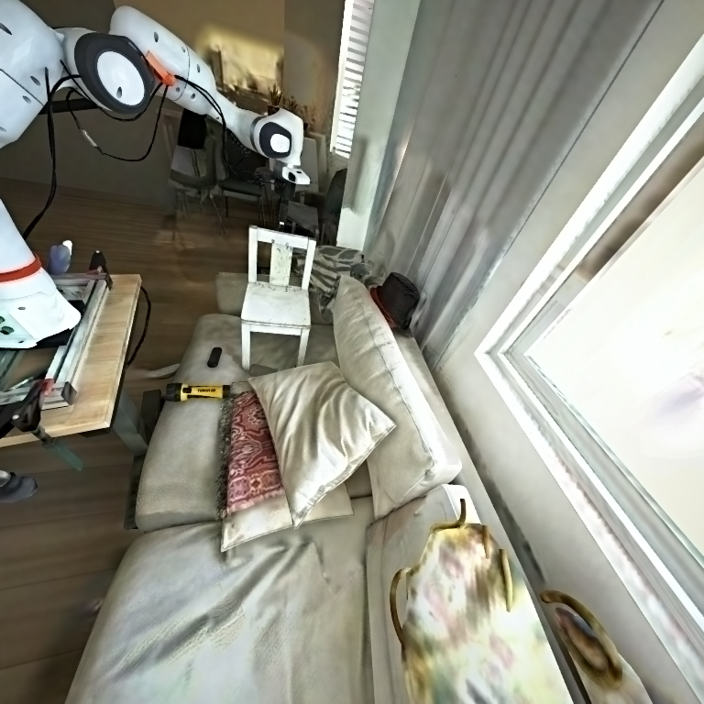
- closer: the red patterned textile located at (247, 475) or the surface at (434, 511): The surface at (434, 511)
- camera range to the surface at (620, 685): 37.2 centimeters
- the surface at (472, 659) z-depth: 39.4 centimeters
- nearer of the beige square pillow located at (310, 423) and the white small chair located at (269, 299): The beige square pillow
